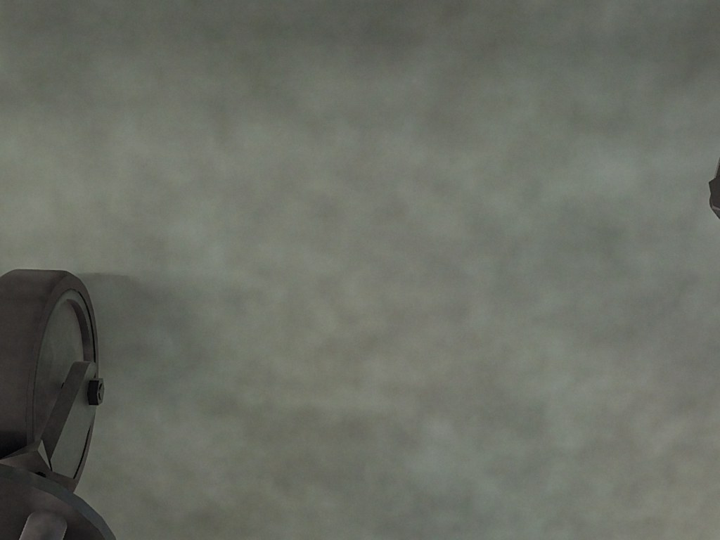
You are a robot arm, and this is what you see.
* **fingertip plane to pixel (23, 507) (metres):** 0.207
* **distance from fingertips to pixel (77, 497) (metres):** 0.395
